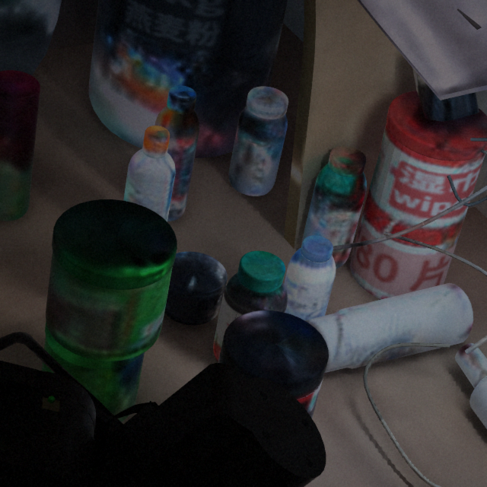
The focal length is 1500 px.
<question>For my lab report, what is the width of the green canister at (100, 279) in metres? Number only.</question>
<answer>0.09</answer>
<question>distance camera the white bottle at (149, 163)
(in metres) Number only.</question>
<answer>1.34</answer>
